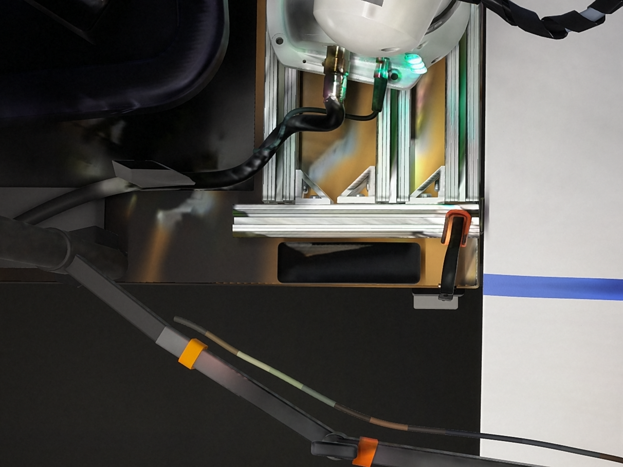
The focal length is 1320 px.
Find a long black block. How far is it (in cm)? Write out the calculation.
Position in the image: (398, 271)
Endpoints: (277, 262), (420, 263)
Apparent size = sqrt((420 - 277)**2 + (263 - 262)**2) = 143 px
Physical size ~ 15.6 cm
Distance from the camera = focal length * physical size / apparent size = 1320 * 15.6 / 143 = 144.0 cm
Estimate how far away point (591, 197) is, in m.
1.47
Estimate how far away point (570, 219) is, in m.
1.47
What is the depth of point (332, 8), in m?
1.08
